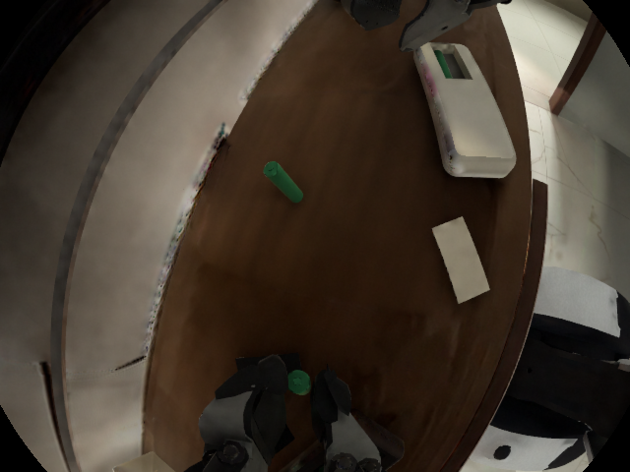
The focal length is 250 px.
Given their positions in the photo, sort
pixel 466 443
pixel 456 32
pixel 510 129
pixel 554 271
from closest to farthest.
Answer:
pixel 466 443 < pixel 510 129 < pixel 456 32 < pixel 554 271

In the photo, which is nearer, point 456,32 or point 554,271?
point 456,32

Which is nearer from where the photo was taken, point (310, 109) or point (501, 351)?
point (501, 351)

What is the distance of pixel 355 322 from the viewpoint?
0.478 ft

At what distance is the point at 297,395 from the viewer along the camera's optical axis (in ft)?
0.470

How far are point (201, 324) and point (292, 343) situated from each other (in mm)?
80

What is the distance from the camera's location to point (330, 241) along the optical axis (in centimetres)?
16.2

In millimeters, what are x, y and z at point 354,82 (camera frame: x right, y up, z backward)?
(36, 138, -189)

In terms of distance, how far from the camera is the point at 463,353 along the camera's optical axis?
12.2 centimetres

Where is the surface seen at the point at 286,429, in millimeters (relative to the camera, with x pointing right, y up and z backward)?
(-14, -97, -96)

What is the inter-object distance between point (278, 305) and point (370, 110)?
0.165 m

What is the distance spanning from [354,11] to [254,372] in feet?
0.597

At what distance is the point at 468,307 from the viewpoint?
12.8 centimetres

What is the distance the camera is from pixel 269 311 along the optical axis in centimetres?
16.3

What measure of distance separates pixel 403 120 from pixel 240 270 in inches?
6.66

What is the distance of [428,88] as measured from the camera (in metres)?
0.152

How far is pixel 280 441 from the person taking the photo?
9.0 cm

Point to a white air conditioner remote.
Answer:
(463, 123)
